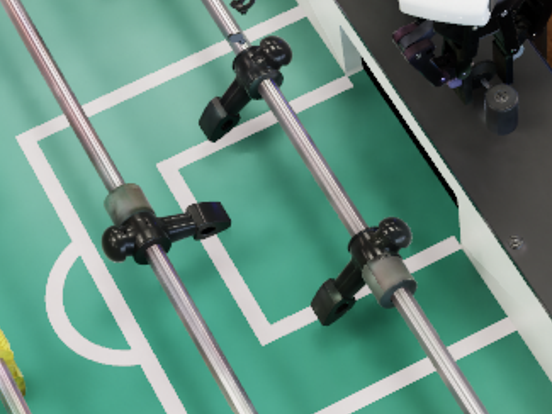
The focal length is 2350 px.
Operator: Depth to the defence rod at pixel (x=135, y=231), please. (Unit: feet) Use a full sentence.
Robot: The distance from the camera to the defence rod at pixel (x=135, y=231) is 6.1 ft.
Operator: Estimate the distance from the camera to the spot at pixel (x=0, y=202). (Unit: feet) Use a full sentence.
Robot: The distance between the lens and the spot at pixel (x=0, y=202) is 6.5 ft.
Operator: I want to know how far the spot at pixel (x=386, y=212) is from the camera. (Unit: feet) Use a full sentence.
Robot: The spot at pixel (x=386, y=212) has a depth from the camera of 6.4 ft.
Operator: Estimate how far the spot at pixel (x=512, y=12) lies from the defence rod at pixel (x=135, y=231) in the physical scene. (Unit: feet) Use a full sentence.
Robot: The real-world distance between the defence rod at pixel (x=135, y=231) and the spot at pixel (x=512, y=12) is approximately 1.1 ft.
